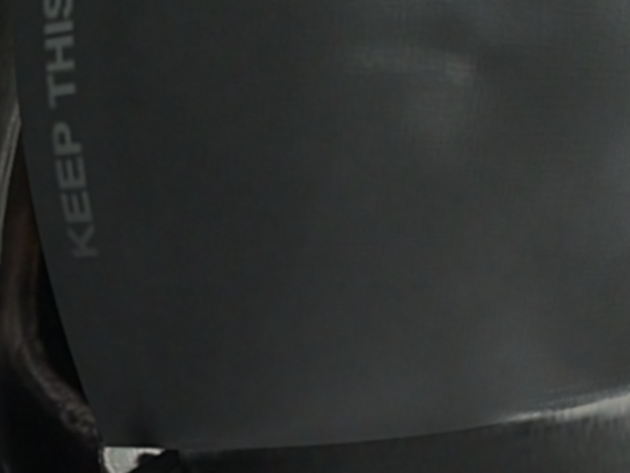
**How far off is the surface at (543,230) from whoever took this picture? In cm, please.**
7.1

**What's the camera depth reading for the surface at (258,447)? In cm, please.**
8.2

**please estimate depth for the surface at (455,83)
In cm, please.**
6.4

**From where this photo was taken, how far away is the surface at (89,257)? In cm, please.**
7.2

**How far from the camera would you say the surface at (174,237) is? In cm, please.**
7.1

